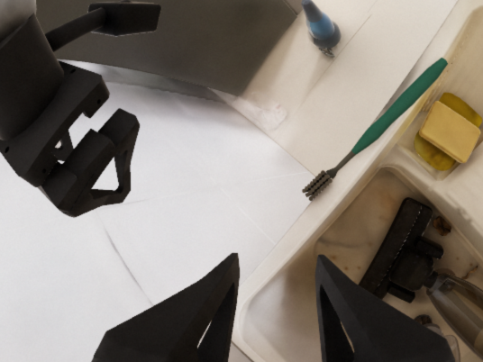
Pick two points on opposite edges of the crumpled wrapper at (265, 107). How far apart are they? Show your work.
Physical size ≈ 14.0 cm
Edge pixels: (256, 120), (273, 99)
Size in pixels = √((273 − 256)² + (120 − 99)²) = 27 px
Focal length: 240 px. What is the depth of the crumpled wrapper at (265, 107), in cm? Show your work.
Depth = focal length × physical size / size in pixels = 240 × 14.0 / 27 = 124.4 cm
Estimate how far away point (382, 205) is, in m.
0.432
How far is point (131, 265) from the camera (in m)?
0.278
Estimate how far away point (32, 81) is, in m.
0.061
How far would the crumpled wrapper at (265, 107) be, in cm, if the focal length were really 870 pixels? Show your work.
Depth = focal length × physical size / size in pixels = 870 × 14.0 / 27 = 451.1 cm
